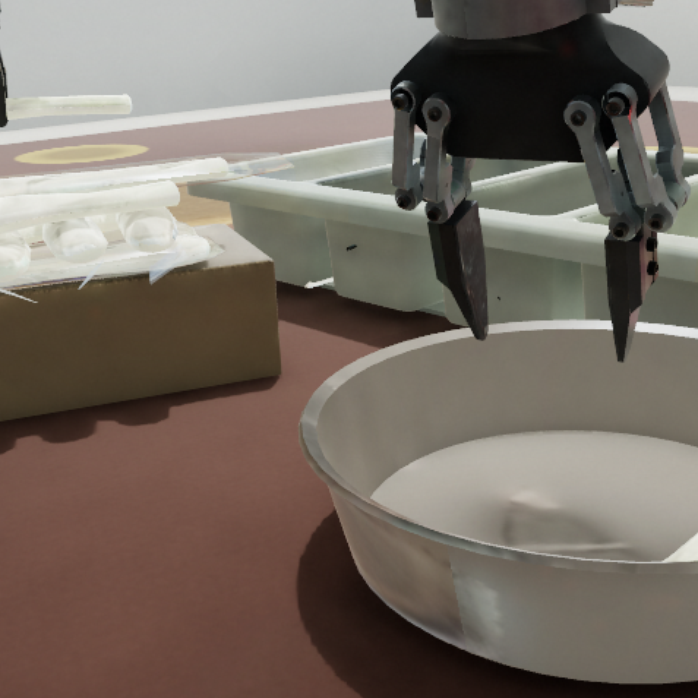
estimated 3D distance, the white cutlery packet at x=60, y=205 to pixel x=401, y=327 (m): 0.27
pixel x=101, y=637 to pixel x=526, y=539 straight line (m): 0.18
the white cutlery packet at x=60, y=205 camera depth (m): 0.60
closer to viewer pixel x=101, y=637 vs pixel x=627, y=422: pixel x=101, y=637
